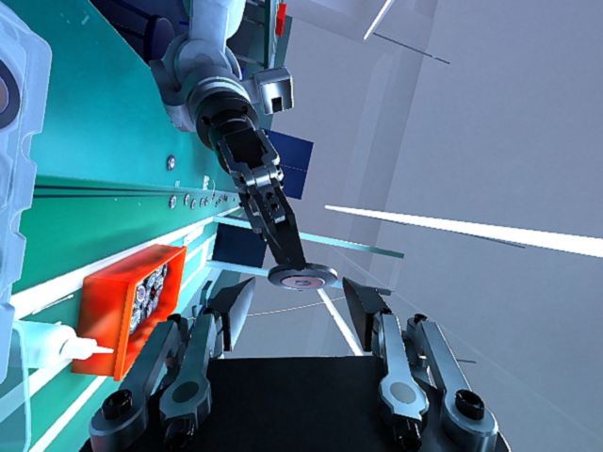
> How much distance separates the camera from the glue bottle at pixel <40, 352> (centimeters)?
28.8
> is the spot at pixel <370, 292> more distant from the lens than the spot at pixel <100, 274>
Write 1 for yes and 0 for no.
0
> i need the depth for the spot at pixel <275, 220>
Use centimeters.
15.2
